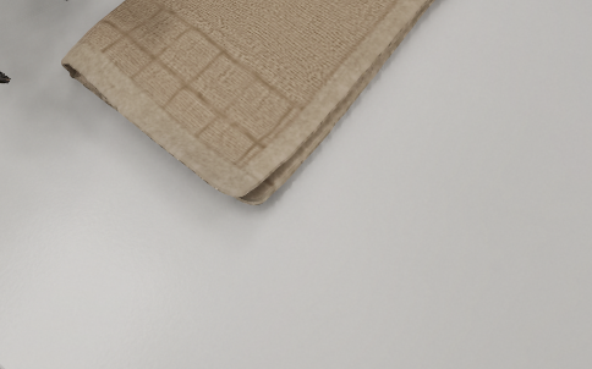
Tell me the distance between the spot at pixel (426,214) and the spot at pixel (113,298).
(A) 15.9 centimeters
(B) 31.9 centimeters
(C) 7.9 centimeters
(A)
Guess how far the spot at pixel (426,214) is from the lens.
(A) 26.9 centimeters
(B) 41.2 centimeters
(A)
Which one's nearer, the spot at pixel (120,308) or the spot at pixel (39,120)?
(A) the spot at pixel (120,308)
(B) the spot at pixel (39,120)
(A)
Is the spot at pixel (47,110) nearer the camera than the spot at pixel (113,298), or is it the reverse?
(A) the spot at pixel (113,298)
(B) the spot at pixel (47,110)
(A)
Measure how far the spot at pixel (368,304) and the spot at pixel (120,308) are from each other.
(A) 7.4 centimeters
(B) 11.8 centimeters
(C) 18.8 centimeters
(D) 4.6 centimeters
(B)
